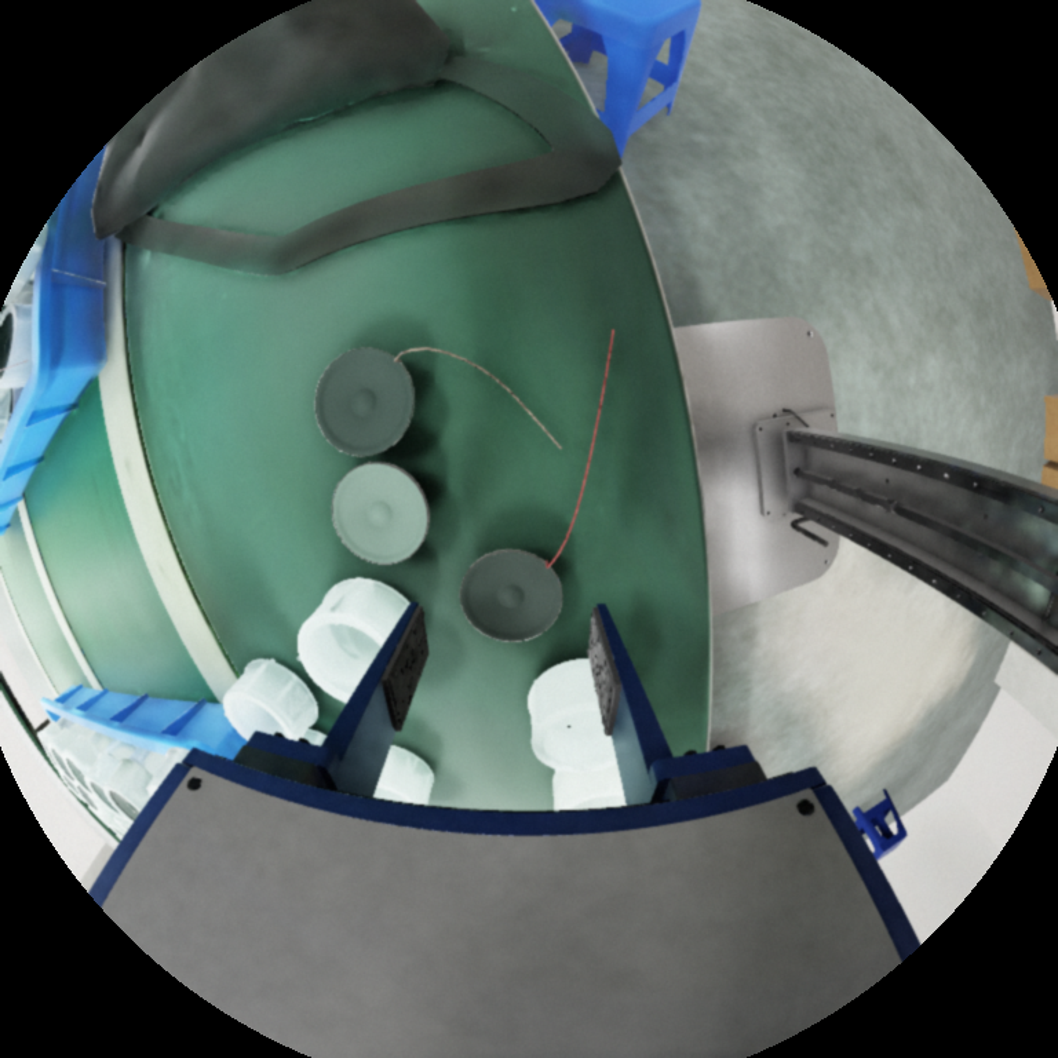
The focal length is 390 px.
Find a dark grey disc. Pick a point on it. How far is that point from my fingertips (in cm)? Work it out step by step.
Where the fingertips would meet: pixel (507, 632), depth ≈ 16.5 cm
Dark grey disc: pixel (493, 591), depth ≈ 19.6 cm
Ahead = object depth − fingertip depth = 19.6 − 16.5 = 3.1 cm
Right of the fingertips ≈ -0.8 cm
Down from the fingertips ≈ -1.3 cm
Distance = √(ahead² + right² + down²) = √(3.1² + (-0.8)² + (-1.3)²) = 3.5 cm
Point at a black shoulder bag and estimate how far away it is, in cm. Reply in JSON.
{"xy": [582, 160], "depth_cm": 13.8}
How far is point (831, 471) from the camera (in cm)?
47.5
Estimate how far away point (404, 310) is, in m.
0.169
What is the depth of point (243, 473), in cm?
19.3
